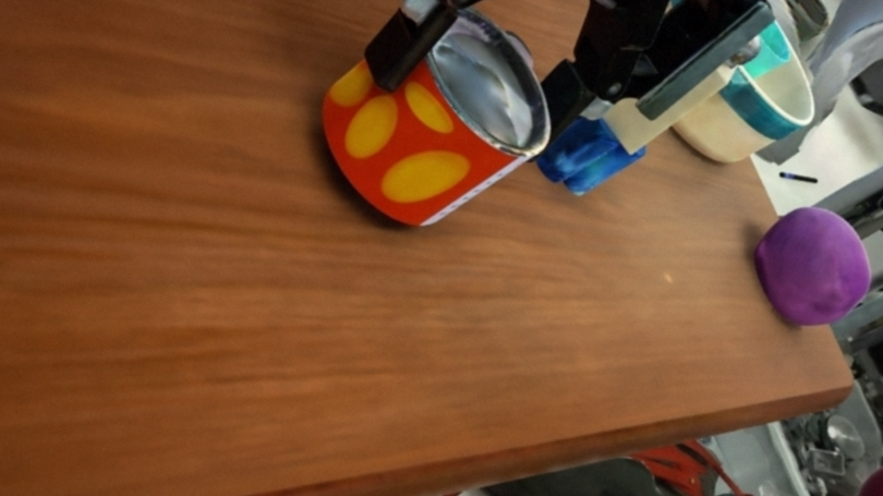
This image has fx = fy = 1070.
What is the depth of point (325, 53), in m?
0.43
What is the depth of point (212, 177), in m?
0.35
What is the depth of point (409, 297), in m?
0.39
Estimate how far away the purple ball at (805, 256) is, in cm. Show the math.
Physical size ~ 6.8 cm
Opposite edges: (780, 218), (845, 316)
Apparent size = sqrt((845 - 780)**2 + (316 - 218)**2) = 118 px
Depth = focal length * physical size / apparent size = 1070 * 6.8 / 118 = 61.7 cm
